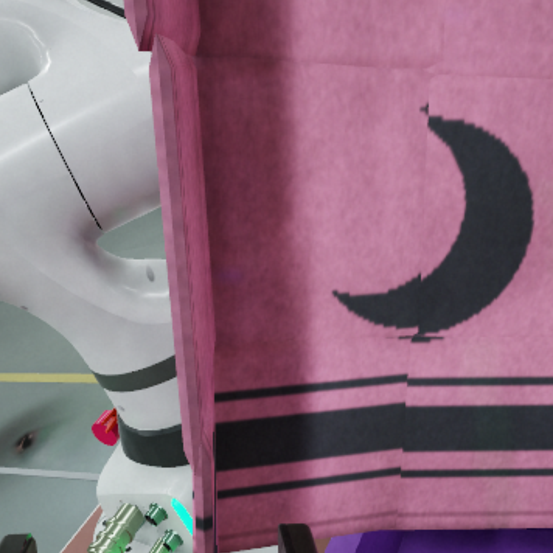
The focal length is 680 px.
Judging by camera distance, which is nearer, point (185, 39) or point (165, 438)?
point (185, 39)

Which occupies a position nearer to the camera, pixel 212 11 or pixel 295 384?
pixel 212 11

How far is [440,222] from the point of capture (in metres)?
0.23

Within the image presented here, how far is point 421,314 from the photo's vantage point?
0.24 m

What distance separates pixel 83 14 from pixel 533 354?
1.178 feet

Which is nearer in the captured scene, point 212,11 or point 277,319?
point 212,11

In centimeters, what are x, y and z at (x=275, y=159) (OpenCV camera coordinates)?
(-0.1, -3.4, 20.6)

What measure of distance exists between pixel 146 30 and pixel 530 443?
0.20 metres

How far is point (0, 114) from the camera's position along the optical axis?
411 mm

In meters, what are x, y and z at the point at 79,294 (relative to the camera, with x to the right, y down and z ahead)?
(-0.128, 0.012, 0.433)

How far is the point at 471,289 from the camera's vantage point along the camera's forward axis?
23.6cm

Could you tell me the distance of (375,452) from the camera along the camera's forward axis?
9.77 inches

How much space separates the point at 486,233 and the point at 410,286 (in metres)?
0.03

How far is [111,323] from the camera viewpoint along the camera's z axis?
0.45 m

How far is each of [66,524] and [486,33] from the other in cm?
197.8

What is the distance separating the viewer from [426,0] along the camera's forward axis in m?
0.20

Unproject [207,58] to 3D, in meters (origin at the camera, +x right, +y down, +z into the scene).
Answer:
(-0.020, -0.060, 0.194)

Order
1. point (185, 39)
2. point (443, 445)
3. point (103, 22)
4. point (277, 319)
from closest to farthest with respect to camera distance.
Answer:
point (185, 39), point (277, 319), point (443, 445), point (103, 22)

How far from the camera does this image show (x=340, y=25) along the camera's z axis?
20.0 cm

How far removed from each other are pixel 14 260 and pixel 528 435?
30.9cm

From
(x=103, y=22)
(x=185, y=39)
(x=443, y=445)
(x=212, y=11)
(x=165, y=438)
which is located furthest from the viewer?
(x=165, y=438)

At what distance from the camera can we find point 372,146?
21.4 cm

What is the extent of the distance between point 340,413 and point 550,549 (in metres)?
0.33
